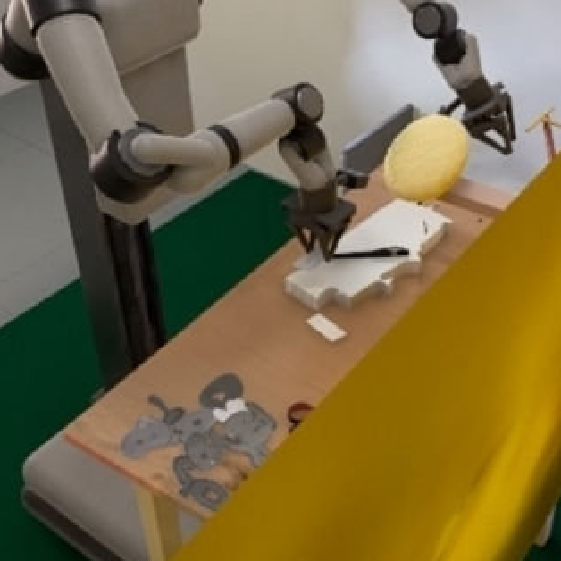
### Straight-line distance, point (158, 177) to the foam slab at pixel (345, 276), in m?
0.4

### How far is the foam slab at pixel (345, 276) from me, looking through this camera, in m?
1.4

### How far would I have to move to get from point (208, 202) to point (197, 84) in a straight line, in m?
0.5

### What's the distance to point (486, 84) from the camera position, in m?
1.4

### Let me know the depth of point (404, 58). Answer in m.
2.4

### distance from camera to point (365, 115), in m?
2.6

### How far into the scene is point (208, 202), counting from the camera, in m?
3.0

